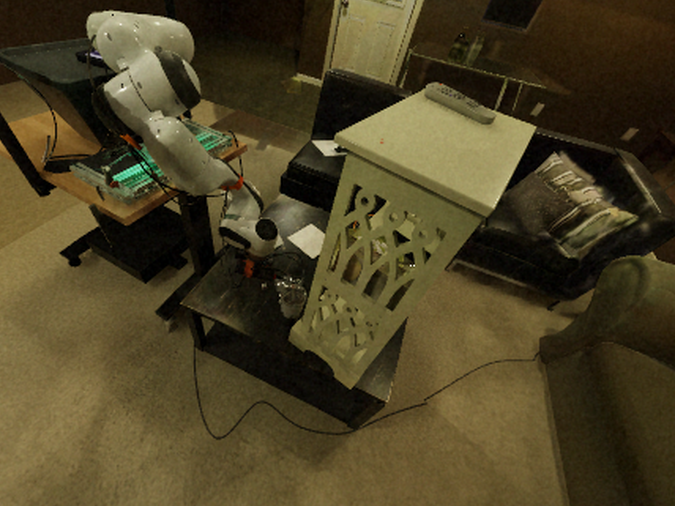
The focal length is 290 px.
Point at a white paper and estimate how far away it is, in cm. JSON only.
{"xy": [311, 240], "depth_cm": 135.8}
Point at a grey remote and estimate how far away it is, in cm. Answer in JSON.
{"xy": [442, 95], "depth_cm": 61.4}
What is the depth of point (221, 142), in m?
1.139
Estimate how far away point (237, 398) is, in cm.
122.1
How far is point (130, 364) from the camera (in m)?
1.246
